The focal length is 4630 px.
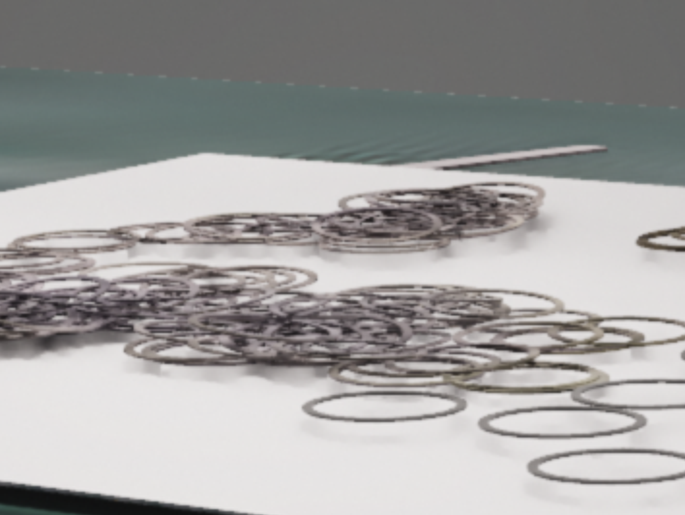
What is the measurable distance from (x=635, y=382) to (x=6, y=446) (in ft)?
0.232

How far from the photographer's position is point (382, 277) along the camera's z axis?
0.605m

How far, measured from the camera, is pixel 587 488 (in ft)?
1.514

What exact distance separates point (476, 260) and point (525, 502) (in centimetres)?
16.5

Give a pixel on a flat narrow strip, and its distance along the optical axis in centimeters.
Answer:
[562,153], 74.8 centimeters

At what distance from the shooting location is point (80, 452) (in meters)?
0.488

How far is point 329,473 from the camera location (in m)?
0.473

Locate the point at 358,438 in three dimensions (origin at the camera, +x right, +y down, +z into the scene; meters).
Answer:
(0.002, 0.019, 0.492)

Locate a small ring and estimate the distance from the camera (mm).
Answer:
[633,415], 489 mm

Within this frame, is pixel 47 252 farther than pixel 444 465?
Yes

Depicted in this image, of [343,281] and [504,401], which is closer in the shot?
[504,401]

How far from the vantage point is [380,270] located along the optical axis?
61.2 centimetres

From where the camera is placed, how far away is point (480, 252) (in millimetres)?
626

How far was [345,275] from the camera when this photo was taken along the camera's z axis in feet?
1.995

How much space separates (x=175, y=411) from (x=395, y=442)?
1.28 inches

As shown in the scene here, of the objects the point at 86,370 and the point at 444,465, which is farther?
the point at 86,370

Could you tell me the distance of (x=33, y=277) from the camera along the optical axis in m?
0.595

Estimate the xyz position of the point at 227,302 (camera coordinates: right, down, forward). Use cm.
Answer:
(-1.4, 0.6, 57.4)

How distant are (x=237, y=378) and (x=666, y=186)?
171 mm
